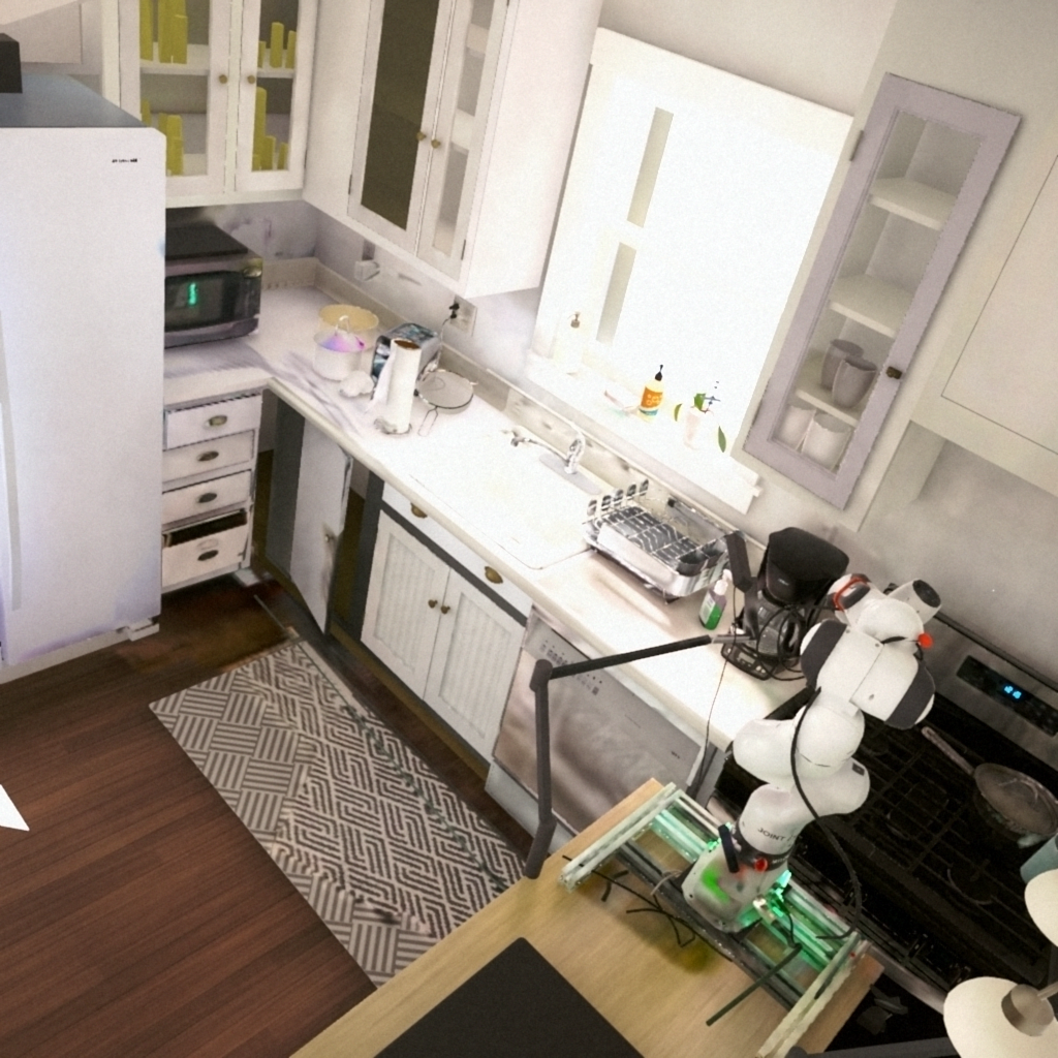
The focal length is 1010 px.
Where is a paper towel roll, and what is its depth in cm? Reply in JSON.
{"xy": [398, 385], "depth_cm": 316.2}
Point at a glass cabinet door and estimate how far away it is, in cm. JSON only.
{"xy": [860, 332], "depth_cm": 223.0}
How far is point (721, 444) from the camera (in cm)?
298.8
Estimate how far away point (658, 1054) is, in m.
1.77
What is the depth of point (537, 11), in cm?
268.9
